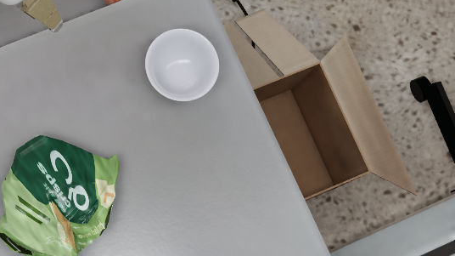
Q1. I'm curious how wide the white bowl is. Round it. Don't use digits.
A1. twelve centimetres

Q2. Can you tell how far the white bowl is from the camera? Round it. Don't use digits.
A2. one hundred eighty-three centimetres

